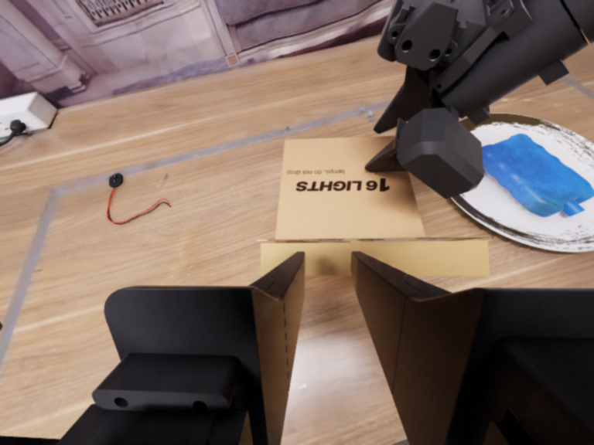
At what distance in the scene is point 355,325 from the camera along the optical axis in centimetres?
25.5

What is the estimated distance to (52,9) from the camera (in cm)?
38.2

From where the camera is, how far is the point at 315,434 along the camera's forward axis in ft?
0.698

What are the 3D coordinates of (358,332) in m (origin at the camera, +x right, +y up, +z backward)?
(0.073, -0.132, -0.251)

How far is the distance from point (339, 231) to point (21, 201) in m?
0.575

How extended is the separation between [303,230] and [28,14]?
0.643 metres

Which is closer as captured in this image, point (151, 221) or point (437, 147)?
point (437, 147)

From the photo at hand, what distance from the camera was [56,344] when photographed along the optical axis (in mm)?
268

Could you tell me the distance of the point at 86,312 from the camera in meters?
0.284

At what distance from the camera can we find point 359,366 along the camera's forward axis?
0.236m

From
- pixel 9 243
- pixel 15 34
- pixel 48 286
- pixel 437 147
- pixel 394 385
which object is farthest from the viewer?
pixel 15 34

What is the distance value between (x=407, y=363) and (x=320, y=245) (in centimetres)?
8.3

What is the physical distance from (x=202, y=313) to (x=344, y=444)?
10.72 inches

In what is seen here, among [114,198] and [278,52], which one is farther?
[278,52]

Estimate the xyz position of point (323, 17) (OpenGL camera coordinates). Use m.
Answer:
(0.062, 0.481, -0.493)

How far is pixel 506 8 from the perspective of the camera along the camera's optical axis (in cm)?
12.2

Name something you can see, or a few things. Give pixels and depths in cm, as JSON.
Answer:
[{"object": "blue plastic freezer block", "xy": [522, 165], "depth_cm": 30.8}]

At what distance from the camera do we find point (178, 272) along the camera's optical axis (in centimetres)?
30.1
